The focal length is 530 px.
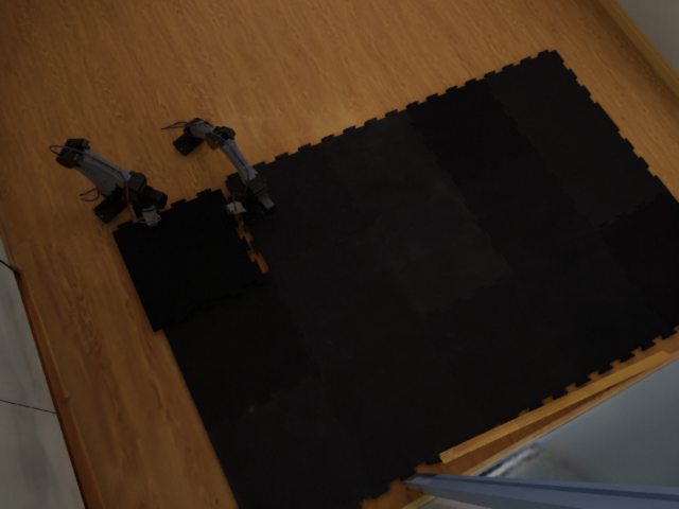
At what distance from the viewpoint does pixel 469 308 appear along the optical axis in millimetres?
2262

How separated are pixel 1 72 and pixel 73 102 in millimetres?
381

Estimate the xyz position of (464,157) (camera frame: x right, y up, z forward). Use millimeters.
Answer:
(599, 466, 2544)

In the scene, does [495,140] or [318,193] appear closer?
[318,193]

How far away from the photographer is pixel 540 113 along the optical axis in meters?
2.686

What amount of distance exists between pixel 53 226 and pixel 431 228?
1.628m

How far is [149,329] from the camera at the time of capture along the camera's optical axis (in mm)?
2117

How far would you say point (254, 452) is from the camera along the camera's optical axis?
6.462 ft

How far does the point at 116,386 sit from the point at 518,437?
1.579m

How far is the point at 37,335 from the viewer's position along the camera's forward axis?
2063mm

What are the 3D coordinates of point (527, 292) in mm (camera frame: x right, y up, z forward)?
(823, -165, 2315)

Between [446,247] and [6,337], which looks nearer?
[6,337]

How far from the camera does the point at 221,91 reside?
8.438 ft

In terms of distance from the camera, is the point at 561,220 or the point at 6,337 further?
the point at 561,220

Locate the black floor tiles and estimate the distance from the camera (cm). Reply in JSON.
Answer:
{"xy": [327, 287], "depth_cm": 223.5}

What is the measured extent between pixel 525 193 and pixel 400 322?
0.897m

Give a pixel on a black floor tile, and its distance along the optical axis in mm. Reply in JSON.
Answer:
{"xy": [199, 271], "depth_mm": 2188}

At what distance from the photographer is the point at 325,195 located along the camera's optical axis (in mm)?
2396

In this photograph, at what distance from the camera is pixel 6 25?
259.5cm
